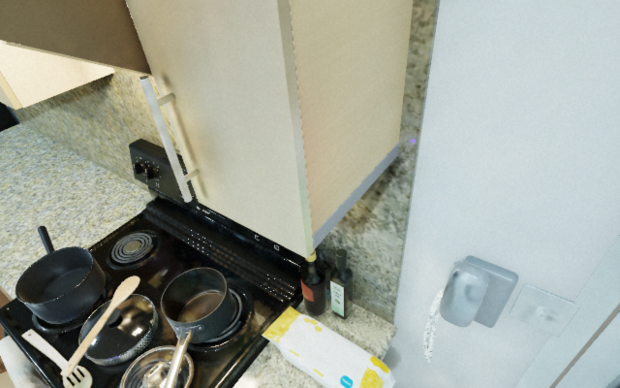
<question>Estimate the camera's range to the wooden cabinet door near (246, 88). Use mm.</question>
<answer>about 389 millimeters</answer>
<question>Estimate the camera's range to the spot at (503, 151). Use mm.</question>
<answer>about 592 millimeters</answer>
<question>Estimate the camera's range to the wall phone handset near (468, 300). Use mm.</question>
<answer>about 728 millimeters</answer>
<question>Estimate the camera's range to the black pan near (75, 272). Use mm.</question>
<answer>about 1201 millimeters</answer>
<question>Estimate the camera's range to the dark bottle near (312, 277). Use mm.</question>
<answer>about 992 millimeters</answer>
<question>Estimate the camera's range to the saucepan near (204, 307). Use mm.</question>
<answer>about 1063 millimeters</answer>
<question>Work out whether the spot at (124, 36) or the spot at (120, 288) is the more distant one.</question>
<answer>the spot at (120, 288)</answer>
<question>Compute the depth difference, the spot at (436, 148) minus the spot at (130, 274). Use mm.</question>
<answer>about -541 millimeters</answer>
